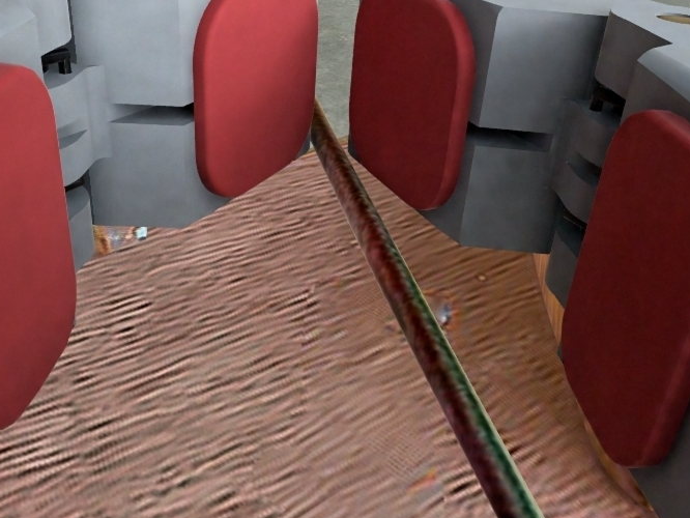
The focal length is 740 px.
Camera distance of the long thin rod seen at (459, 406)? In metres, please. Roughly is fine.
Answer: 0.09 m
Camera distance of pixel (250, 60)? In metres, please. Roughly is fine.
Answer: 0.10 m
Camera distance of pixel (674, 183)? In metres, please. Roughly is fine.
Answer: 0.06 m
